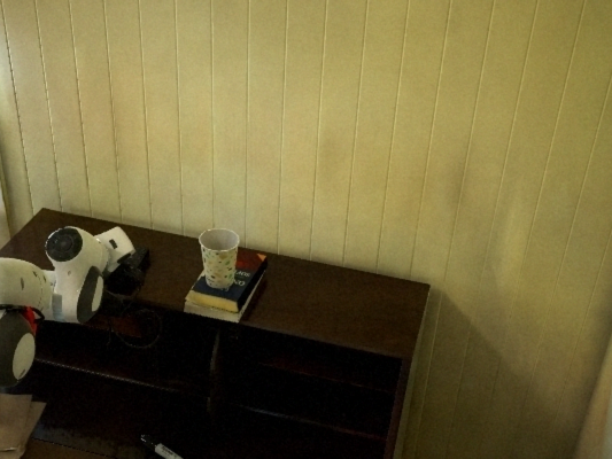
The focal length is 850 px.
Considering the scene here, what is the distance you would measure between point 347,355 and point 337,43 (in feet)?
2.321

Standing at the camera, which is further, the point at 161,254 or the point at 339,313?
the point at 161,254

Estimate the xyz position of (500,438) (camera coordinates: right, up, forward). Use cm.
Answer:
(51.6, -55.8, 225.7)

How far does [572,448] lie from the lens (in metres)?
2.208

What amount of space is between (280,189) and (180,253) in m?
0.290

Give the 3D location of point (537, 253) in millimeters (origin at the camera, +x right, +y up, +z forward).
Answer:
(528, -54, 1929)

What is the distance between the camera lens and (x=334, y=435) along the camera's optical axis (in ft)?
6.386

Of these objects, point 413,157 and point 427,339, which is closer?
point 413,157

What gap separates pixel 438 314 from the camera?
209.5 cm

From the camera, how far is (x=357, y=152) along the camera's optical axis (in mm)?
1913

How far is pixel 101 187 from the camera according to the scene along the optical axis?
2158mm

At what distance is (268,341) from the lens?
2001 millimetres

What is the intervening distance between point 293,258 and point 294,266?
33 millimetres

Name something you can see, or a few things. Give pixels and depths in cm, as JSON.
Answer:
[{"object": "book", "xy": [248, 259], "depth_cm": 197.6}, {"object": "paper cup", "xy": [218, 274], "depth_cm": 184.8}]

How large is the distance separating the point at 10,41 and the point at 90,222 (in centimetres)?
46.9

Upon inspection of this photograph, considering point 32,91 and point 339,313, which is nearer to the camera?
point 339,313

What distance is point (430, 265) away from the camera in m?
2.024

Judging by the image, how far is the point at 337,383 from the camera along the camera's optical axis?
2081mm
